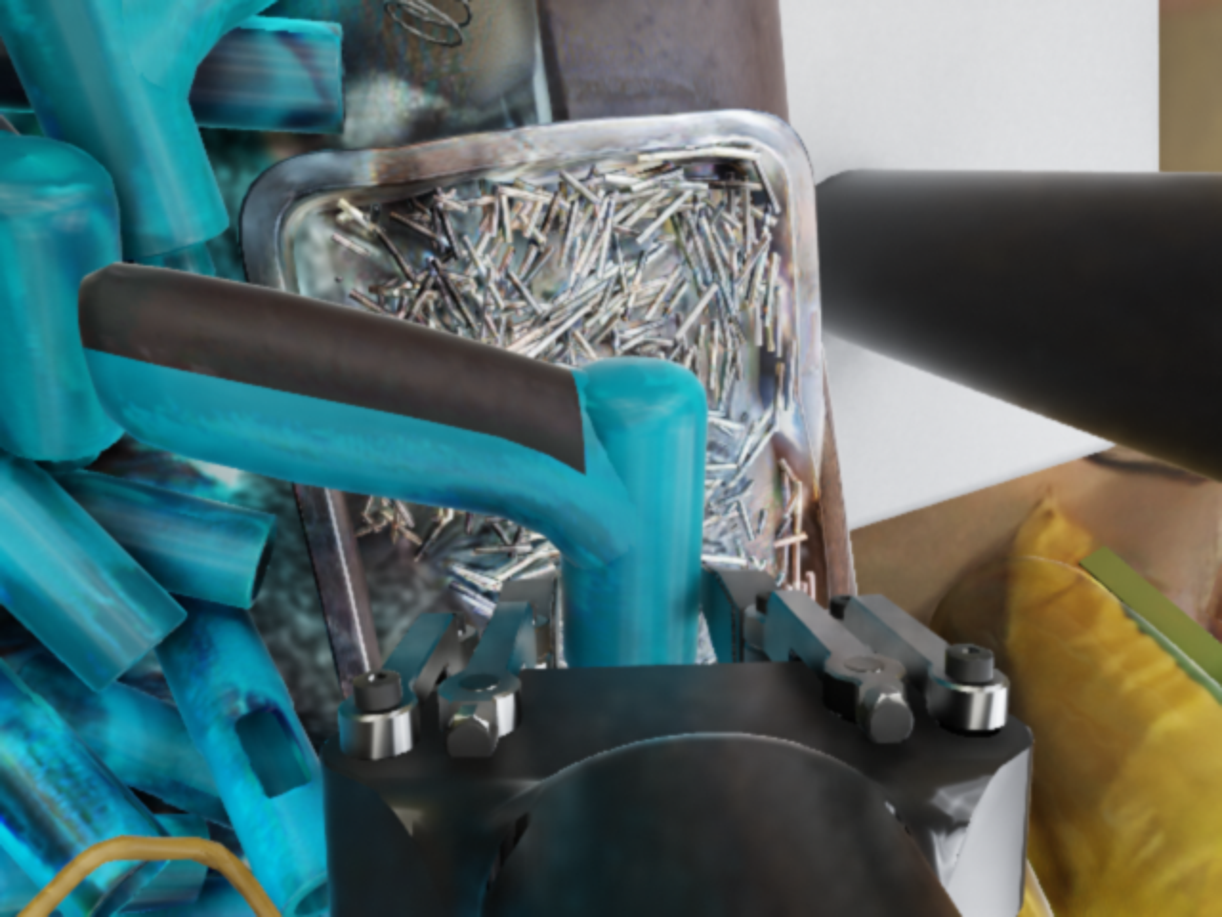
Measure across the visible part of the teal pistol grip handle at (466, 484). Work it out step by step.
True size ≈ 12.1 cm
Edges: (111, 419), (702, 528)
Apparent size = √((702 − 111)² + (528 − 419)²) = 601 px
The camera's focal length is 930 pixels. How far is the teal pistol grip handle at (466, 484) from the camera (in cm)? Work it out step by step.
Distance from the camera = focal length × true size / apparent size = 930 × 12.1 / 601 = 18.7 cm
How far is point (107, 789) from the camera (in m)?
0.251
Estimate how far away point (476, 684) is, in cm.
12.3
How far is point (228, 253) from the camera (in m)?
0.264
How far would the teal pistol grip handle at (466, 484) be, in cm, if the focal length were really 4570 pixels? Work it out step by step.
Distance from the camera = focal length × true size / apparent size = 4570 × 12.1 / 601 = 92.0 cm
